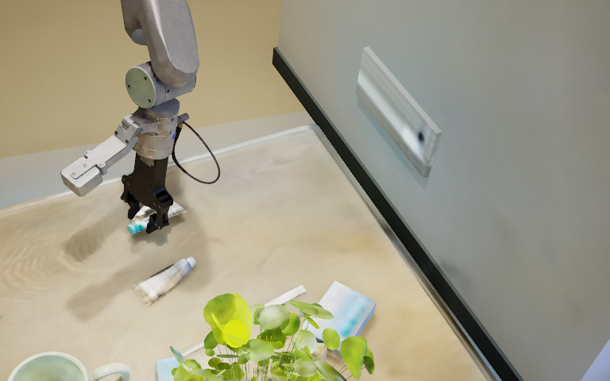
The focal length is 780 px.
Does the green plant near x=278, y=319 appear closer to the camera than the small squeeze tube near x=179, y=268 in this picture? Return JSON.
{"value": true}
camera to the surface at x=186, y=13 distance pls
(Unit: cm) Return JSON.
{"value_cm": 106.7}
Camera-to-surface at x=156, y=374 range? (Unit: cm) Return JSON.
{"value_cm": 107.2}
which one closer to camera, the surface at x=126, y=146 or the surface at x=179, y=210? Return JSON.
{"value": "surface at x=126, y=146"}
